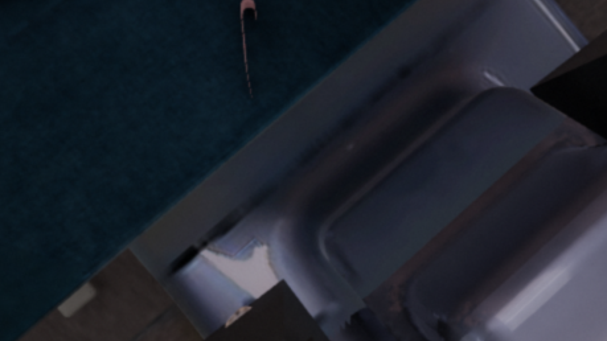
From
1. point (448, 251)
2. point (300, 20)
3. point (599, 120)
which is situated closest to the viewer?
point (300, 20)

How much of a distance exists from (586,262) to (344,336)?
0.418m

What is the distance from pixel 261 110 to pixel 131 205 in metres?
0.103

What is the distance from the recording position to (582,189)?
1.429ft

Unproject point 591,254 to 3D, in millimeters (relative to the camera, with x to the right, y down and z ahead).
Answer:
(175, 51, 409)

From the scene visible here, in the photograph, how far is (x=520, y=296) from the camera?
1.343 feet

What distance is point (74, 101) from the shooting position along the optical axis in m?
0.433

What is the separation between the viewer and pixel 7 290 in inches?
16.79

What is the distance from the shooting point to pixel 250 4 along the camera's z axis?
0.432 meters

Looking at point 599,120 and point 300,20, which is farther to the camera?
point 599,120

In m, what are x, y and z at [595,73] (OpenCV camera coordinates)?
(0.276, -0.092, 0.633)

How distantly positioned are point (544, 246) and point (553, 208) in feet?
0.125

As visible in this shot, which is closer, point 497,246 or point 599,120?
point 497,246

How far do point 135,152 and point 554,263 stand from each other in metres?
0.271

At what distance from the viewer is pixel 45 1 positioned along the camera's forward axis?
43.5cm

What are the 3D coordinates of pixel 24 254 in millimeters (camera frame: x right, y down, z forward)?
(-177, 53, 428)

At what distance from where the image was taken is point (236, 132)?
435mm

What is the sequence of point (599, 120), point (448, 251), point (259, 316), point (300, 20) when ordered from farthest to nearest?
point (599, 120)
point (259, 316)
point (448, 251)
point (300, 20)

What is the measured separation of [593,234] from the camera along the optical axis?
412mm

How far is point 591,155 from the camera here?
483 millimetres

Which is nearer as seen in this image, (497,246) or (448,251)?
(497,246)

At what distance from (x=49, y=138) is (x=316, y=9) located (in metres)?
0.192

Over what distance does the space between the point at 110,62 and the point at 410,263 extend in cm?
30.6
